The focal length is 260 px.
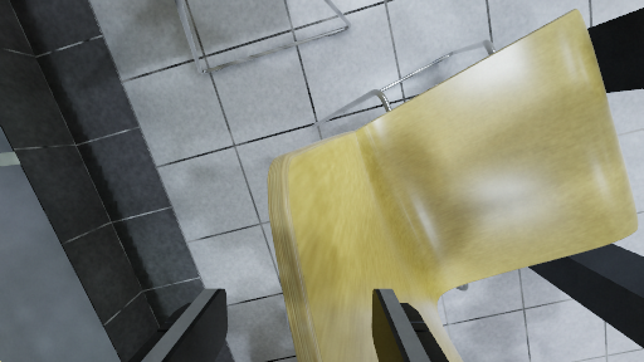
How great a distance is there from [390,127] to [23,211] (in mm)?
1006

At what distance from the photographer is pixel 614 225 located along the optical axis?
451 millimetres

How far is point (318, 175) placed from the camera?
0.439 ft

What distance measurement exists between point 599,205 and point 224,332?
0.621 m

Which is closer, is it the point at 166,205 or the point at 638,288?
the point at 638,288

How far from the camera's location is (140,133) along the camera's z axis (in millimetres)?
894

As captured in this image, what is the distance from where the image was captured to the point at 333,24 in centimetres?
81.0

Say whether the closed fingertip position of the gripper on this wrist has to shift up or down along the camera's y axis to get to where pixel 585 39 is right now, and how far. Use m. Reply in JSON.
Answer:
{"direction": "up", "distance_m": 0.270}

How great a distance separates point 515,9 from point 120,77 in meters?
1.285

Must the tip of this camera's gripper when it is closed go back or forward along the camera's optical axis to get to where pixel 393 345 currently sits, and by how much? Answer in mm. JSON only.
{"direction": "back", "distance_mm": 26}

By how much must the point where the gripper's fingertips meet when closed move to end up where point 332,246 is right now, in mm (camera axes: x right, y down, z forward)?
(14, -19, 28)

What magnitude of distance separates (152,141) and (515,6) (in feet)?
4.124

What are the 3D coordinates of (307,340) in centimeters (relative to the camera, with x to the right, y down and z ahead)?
(-0.5, 5.3, 8.5)

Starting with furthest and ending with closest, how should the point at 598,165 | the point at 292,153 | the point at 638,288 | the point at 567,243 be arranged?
the point at 638,288 → the point at 567,243 → the point at 598,165 → the point at 292,153

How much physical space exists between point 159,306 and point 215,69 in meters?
0.946

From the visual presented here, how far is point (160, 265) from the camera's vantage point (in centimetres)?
100.1

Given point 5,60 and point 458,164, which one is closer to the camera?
point 458,164

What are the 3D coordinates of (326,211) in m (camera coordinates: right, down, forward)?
(0.002, 0.016, 0.131)

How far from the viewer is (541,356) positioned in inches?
41.47

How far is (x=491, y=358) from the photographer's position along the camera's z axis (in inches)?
41.77

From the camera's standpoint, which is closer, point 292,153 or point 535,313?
point 292,153

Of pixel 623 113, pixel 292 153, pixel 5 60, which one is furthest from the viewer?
pixel 623 113

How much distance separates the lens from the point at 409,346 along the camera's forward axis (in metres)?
0.068

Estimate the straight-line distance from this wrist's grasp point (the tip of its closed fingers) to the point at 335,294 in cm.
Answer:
2.1

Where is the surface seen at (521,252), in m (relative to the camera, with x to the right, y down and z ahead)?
(0.375, 0.134, 0.483)

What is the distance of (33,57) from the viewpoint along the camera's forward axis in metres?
0.841

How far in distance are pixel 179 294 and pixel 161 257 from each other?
0.563 ft
